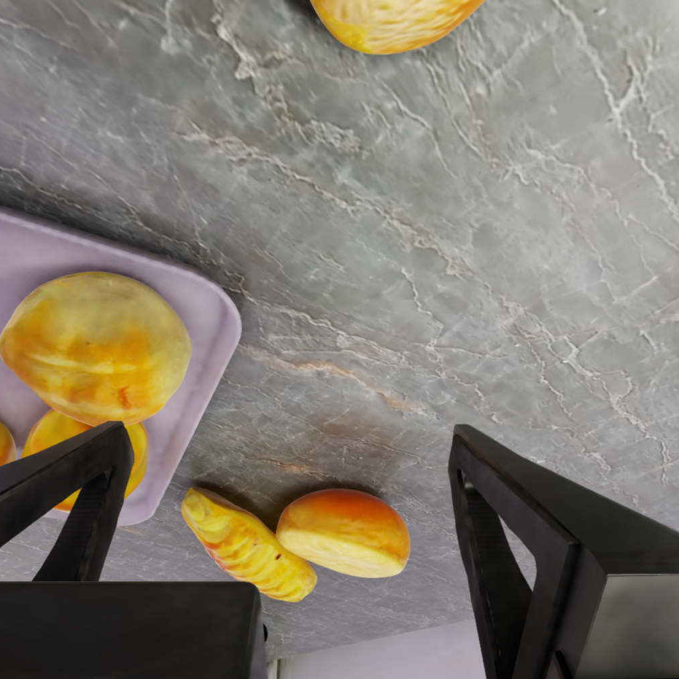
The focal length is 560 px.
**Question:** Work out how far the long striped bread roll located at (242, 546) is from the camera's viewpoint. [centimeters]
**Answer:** 37.7cm

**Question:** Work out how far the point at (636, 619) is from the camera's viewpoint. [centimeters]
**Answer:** 7.8cm

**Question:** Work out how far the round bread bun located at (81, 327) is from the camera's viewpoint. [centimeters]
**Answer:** 23.0cm

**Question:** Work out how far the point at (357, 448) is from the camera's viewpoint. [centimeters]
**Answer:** 37.8cm

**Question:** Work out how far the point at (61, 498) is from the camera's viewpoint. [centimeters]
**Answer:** 11.7cm

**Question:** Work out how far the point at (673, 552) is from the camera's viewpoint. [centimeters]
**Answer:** 7.8cm

